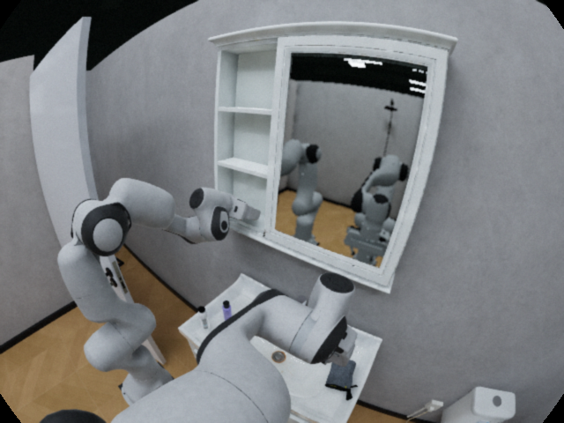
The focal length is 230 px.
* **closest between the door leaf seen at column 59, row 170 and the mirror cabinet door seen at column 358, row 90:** The mirror cabinet door.
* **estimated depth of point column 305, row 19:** 0.596 metres.
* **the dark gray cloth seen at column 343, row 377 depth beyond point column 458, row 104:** 0.264 metres.
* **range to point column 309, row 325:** 0.352 metres.
